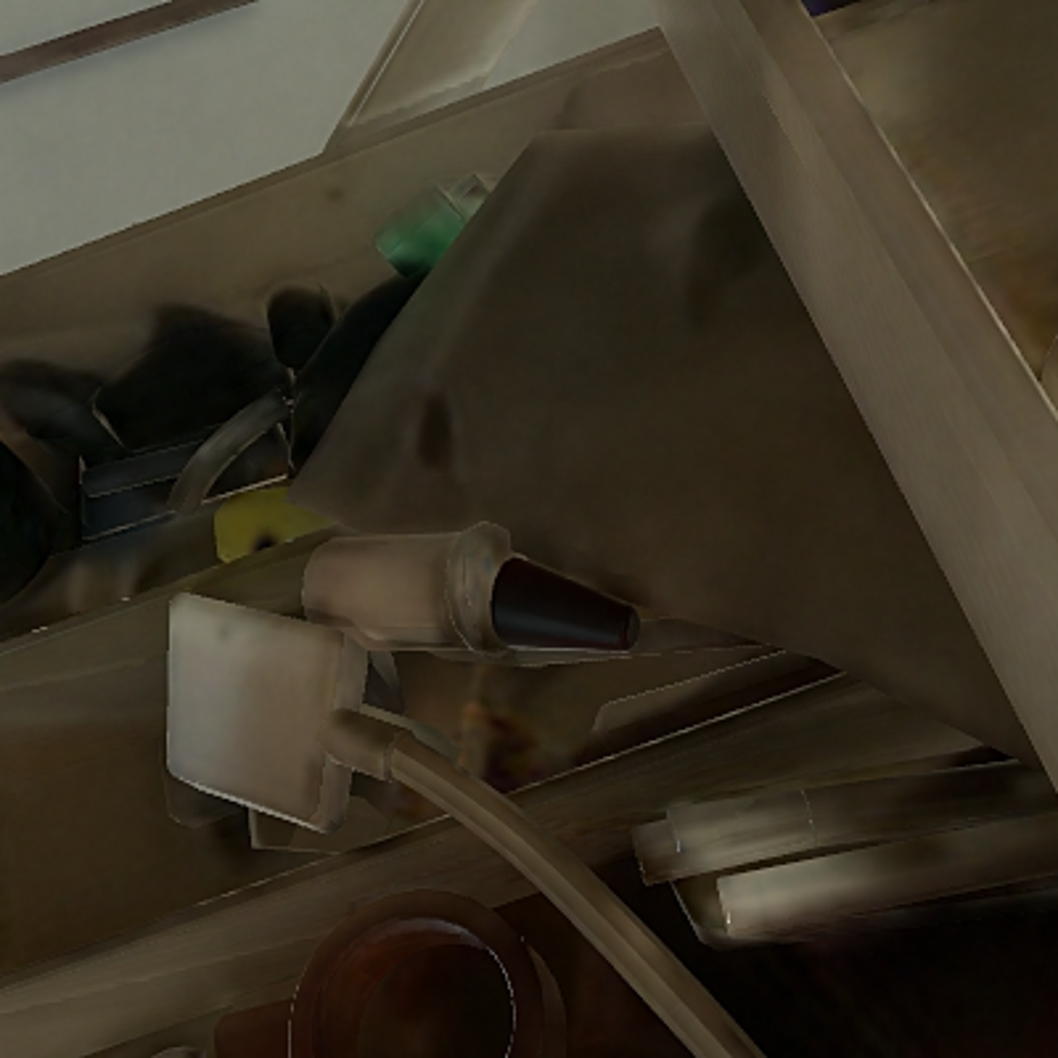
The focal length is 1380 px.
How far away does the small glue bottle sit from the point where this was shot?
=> The camera is 13.9cm from the small glue bottle.
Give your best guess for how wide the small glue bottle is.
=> Best guess: 1.3cm.
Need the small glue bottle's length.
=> I'd put the small glue bottle at 3.1cm.
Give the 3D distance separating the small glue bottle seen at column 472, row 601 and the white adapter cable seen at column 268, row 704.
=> Somewhere around 2.4cm.
